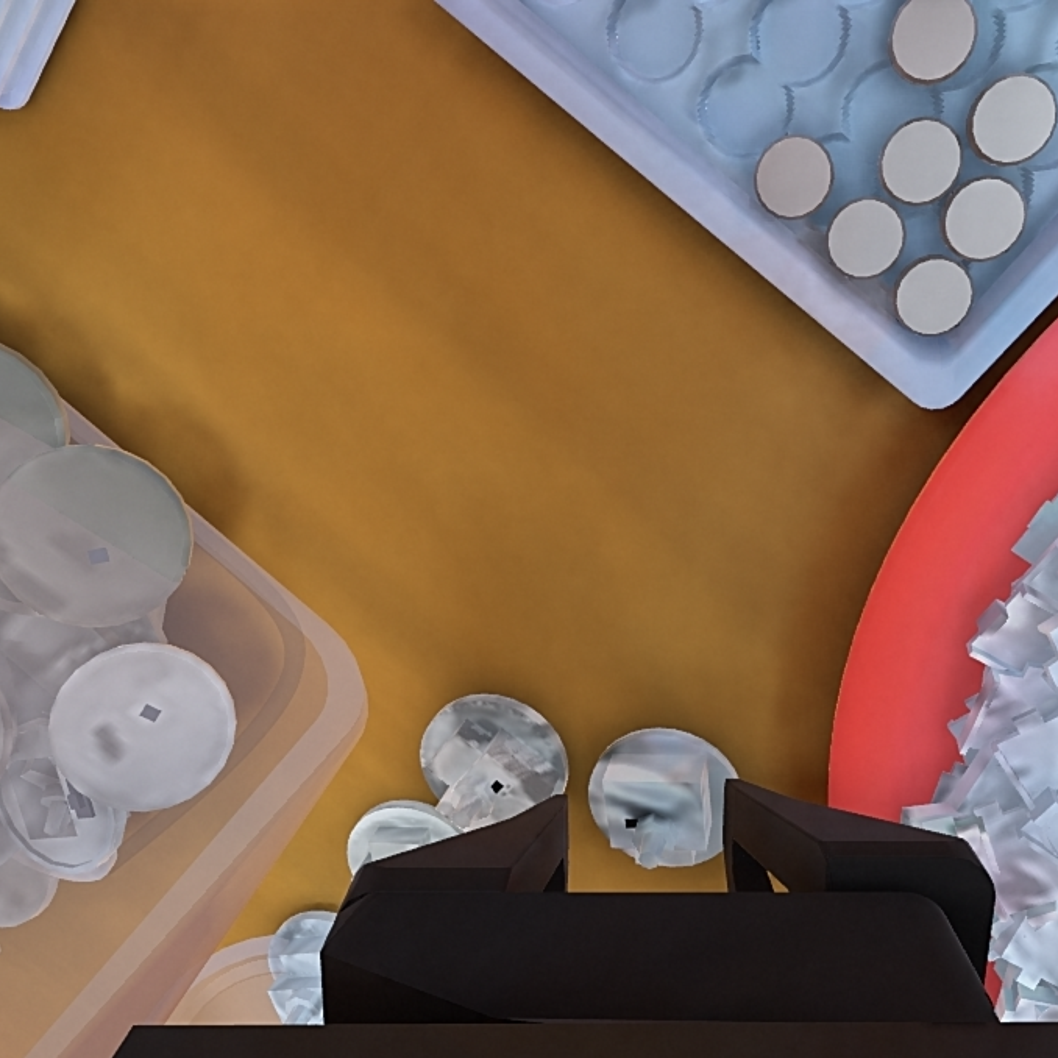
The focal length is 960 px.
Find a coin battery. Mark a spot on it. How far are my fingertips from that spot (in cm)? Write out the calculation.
Where the fingertips would meet: pixel (645, 817), depth ≈ 19.1 cm
Coin battery: pixel (798, 186), depth ≈ 13.5 cm
Forward = object depth - fingertip depth = 13.5 - 19.1 = -5.6 cm
Right of the fingertips ≈ 2.0 cm
Down from the fingertips ≈ -10.1 cm
Straight-line distance = √(forward² + right² + down²) = √((-5.6)² + 2.0² + (-10.1)²) = 11.7 cm
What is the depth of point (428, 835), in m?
0.215
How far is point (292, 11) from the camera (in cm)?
15.9
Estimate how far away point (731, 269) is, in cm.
16.1
